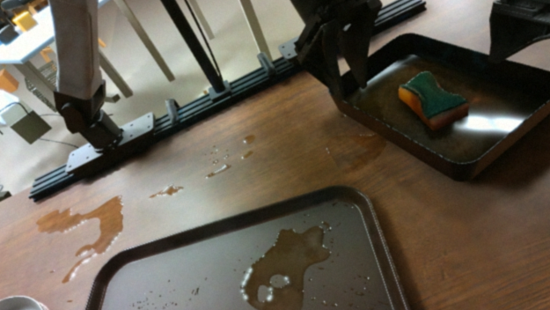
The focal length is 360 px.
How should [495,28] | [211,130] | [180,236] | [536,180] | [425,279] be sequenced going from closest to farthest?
[425,279], [536,180], [495,28], [180,236], [211,130]

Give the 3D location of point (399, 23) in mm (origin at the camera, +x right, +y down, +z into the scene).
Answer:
(250, -265, 720)

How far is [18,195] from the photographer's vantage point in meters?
0.79

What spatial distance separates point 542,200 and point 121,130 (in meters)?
0.71

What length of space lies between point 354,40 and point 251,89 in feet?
0.94

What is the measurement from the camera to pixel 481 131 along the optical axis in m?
0.46

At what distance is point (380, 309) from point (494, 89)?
35.1 centimetres

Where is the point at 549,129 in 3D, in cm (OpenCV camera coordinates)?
(33.8, -3.2, 43.9)

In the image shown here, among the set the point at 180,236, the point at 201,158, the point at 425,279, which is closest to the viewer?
the point at 425,279

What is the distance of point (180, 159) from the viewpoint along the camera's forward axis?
669 mm

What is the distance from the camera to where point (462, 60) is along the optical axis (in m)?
0.54

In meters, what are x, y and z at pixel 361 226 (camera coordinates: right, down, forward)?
(0.105, 0.088, 0.436)

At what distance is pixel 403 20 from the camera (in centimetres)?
71.9

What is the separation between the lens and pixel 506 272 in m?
0.35

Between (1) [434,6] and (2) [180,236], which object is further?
(1) [434,6]

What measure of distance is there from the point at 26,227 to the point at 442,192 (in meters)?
0.74

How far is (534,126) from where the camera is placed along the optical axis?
449 mm

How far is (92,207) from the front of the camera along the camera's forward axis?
2.183ft

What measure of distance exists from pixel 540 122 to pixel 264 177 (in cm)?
37.6

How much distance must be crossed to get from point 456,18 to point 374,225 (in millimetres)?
470

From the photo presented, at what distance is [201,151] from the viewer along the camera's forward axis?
664 millimetres

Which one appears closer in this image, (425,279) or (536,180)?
(425,279)

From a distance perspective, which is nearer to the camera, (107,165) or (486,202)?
(486,202)
